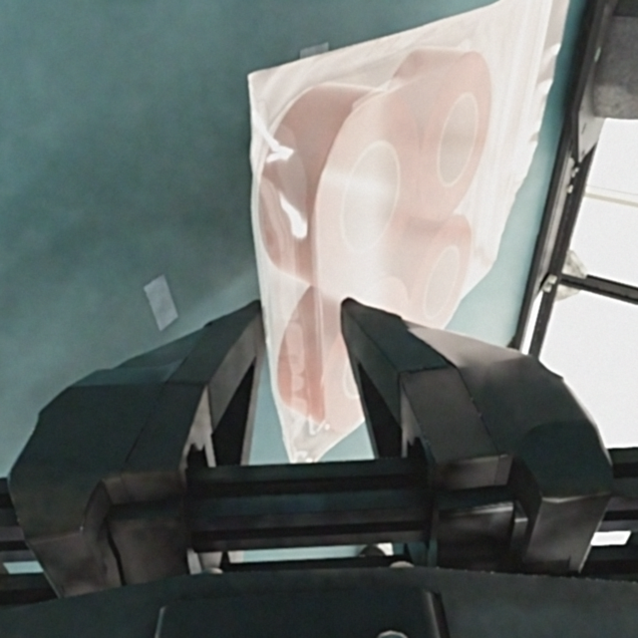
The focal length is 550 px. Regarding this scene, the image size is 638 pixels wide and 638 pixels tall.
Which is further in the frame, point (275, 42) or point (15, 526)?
point (275, 42)

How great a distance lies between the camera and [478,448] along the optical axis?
0.081 meters

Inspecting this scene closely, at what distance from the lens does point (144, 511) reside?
83mm

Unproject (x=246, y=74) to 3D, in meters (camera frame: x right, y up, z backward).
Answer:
(-0.022, 0.073, -0.164)

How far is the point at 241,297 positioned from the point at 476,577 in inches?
5.78

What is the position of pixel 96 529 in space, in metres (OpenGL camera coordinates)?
(-0.033, -0.031, -0.082)

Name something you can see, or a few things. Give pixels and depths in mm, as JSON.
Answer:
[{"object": "clear zip bag", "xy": [412, 191], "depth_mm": 181}]

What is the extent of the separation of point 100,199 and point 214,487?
0.266 ft

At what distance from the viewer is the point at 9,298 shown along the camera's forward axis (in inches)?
4.90

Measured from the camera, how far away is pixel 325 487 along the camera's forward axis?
0.303 feet

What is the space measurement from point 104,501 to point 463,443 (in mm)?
54

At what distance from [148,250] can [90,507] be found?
89 mm

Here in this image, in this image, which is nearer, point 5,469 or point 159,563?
point 159,563

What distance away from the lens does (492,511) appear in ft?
0.269

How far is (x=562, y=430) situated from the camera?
0.267 feet

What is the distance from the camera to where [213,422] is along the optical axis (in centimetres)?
10.1

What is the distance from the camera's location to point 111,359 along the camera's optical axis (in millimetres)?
155

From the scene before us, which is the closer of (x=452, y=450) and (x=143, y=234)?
(x=452, y=450)
